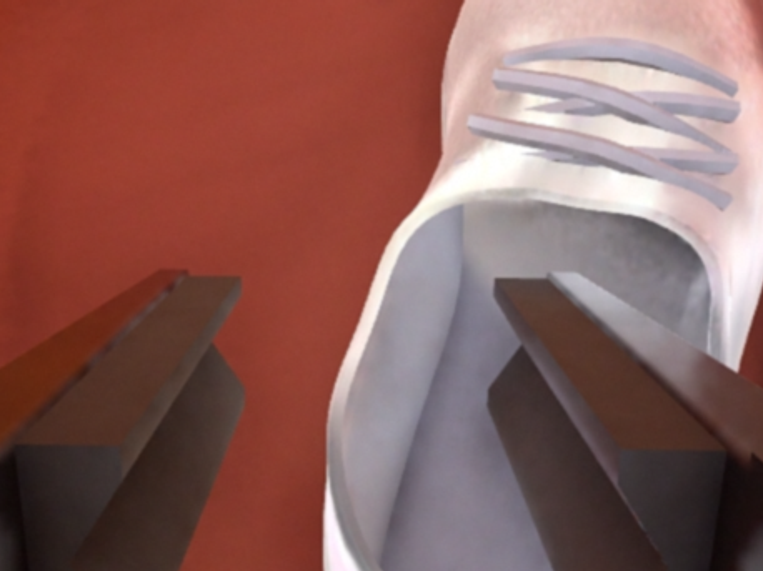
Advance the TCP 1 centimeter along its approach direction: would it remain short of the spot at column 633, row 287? yep
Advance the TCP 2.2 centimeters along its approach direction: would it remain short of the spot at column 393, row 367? nope
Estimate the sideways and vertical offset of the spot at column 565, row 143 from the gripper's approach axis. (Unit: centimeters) Move the gripper 2.8 centimeters to the right and 2.7 centimeters up.
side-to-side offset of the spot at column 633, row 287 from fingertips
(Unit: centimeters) Around 4.8 centimeters to the right.
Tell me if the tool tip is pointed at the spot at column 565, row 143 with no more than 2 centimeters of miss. nope
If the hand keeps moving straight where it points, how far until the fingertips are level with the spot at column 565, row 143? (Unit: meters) It's 0.005 meters.
